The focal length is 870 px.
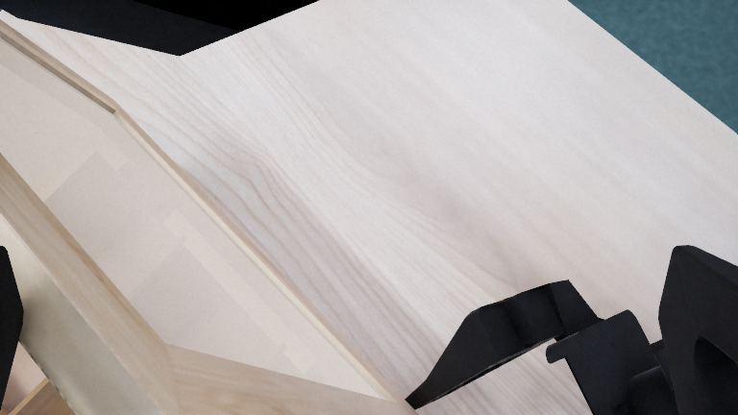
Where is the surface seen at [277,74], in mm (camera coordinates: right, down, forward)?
(-52, -76, 499)

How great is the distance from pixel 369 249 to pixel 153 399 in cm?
32.8

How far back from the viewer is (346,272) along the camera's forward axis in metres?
0.45

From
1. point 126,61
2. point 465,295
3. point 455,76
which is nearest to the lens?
point 465,295

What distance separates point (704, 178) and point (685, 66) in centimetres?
73.3

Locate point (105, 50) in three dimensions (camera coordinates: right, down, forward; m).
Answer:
(-0.160, -0.096, 0.531)

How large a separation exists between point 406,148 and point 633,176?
11.7cm

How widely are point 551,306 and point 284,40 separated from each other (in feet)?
0.79

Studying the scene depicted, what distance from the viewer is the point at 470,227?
446 millimetres

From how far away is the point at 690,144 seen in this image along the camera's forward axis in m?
0.43

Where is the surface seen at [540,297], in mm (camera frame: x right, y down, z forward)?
(68, 35, 344)

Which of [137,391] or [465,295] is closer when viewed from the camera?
[137,391]

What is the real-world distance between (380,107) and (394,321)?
0.390ft

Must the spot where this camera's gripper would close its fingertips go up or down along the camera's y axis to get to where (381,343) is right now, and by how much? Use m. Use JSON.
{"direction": "down", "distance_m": 0.057}

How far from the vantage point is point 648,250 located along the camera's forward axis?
0.42 m

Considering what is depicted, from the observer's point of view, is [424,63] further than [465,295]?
Yes

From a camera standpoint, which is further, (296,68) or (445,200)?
(296,68)

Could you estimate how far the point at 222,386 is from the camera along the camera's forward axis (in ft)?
0.53

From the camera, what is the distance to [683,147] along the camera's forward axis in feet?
1.42

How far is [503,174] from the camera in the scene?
45.1cm

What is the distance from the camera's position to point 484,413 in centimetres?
41.6

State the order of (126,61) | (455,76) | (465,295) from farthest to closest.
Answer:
(126,61) > (455,76) > (465,295)

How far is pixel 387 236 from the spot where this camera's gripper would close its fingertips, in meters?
0.32

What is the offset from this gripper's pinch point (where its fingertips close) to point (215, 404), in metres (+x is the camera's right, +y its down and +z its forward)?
(-0.022, 0.023, 0.015)

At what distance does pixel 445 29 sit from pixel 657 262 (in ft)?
0.56

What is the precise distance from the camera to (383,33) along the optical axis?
19.36 inches

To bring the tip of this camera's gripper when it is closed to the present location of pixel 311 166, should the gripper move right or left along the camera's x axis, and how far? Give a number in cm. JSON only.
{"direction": "left", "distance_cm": 2.7}
